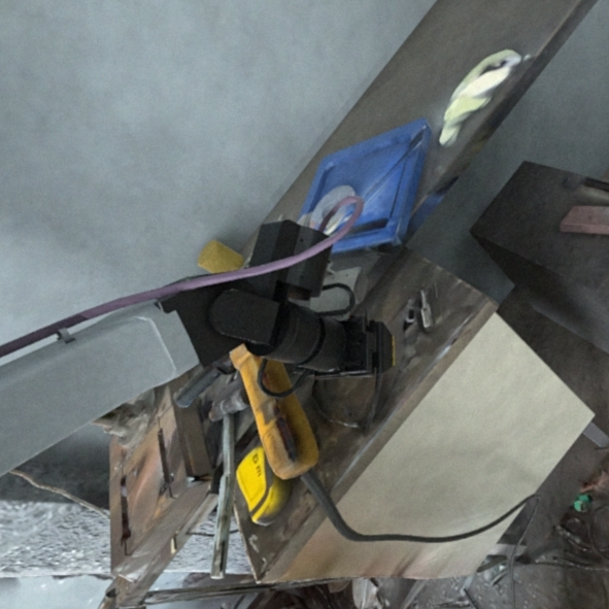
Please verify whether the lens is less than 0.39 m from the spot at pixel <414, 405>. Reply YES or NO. NO.
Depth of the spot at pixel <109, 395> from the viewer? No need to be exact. 0.29 m.
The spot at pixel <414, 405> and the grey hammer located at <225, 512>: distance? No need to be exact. 0.30 m.
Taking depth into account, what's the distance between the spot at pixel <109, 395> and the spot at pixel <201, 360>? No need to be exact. 0.06 m.
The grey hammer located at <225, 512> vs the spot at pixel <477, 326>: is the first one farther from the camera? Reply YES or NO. YES.
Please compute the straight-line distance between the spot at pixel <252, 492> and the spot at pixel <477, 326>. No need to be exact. 0.38 m.
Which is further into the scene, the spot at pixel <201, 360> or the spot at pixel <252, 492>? The spot at pixel <252, 492>.
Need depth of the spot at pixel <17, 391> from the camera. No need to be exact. 0.27 m.
